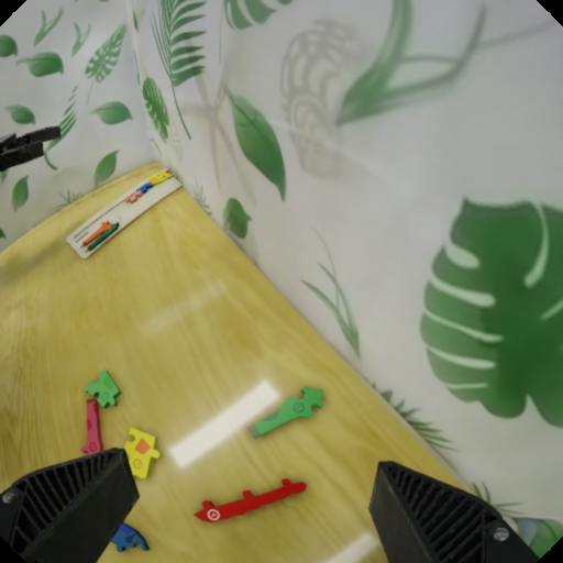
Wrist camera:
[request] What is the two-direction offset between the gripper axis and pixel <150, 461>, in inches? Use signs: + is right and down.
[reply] [-4.8, 4.1]
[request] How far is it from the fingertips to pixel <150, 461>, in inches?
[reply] 7.6
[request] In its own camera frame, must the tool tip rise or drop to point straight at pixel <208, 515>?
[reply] down
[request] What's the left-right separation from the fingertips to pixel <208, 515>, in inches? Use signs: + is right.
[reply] -2.3
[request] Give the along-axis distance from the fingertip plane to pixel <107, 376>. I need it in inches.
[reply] 6.3
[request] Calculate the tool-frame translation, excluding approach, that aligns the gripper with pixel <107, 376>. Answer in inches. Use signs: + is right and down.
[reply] [-7.8, 1.5]
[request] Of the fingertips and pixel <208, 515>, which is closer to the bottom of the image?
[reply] pixel <208, 515>
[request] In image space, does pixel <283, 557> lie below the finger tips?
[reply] yes
